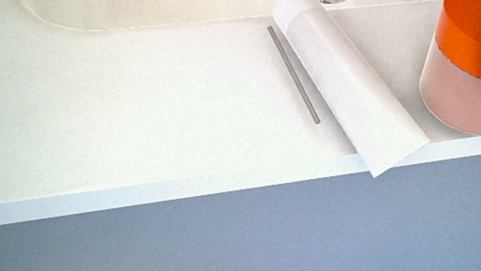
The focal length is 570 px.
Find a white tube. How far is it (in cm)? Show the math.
Location: (386, 122)
Edges: (326, 102), (374, 71)
Apparent span = sqrt((374 - 326)^2 + (102 - 71)^2) = 57 px
Actual span ≈ 2.8 cm
Distance from the camera = focal length * actual span / apparent span = 570 * 2.8 / 57 = 28.0 cm
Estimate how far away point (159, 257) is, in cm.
32.3
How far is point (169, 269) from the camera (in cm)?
33.5
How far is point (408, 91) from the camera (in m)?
0.307
